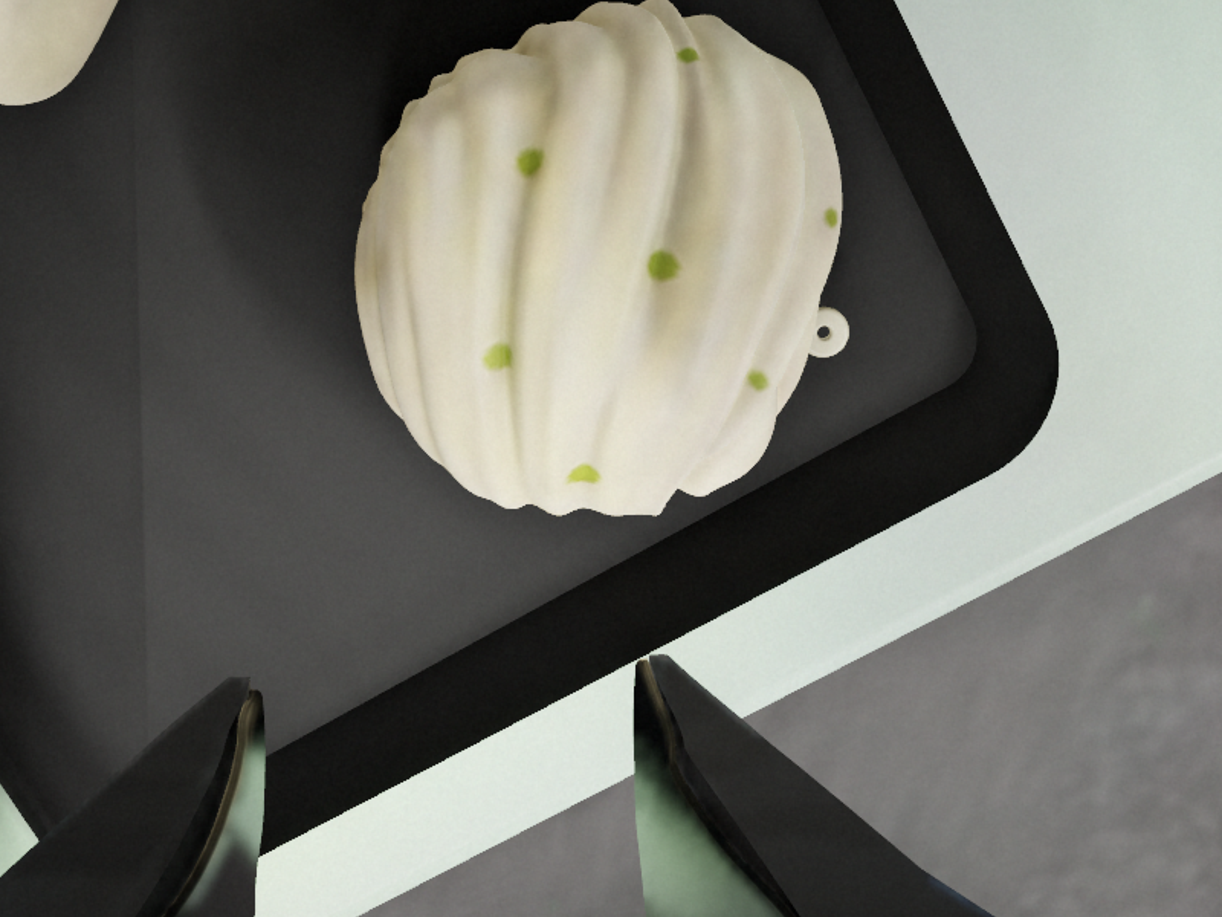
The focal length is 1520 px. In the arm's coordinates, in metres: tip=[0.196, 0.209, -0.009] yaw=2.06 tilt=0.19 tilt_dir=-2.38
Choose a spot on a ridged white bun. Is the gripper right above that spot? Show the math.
Ridged white bun: pixel (598, 323)
Going straight down, the gripper lands at: (477, 499)
Gap right in the image: about 0.015 m
Gap up in the image: about 0.030 m
Image right, in the arm's axes = (cos(yaw), sin(yaw)) = (cos(2.06), sin(2.06)) = (-0.470, 0.883)
Image up, in the arm's axes = (-sin(yaw), cos(yaw)) = (-0.883, -0.470)
Move = gap right * image right + gap up * image up = 0.015 * (-0.470, 0.883) + 0.030 * (-0.883, -0.470) = (-0.034, -0.001) m
Target = tip + move = (0.196, 0.209) + (-0.034, -0.001) = (0.162, 0.208) m
Distance to move = sqrt((-0.034)^2 + (-0.001)^2) = 0.034 m
Lined up (within 0.02 m)? 0.034 >= 0.02, so no
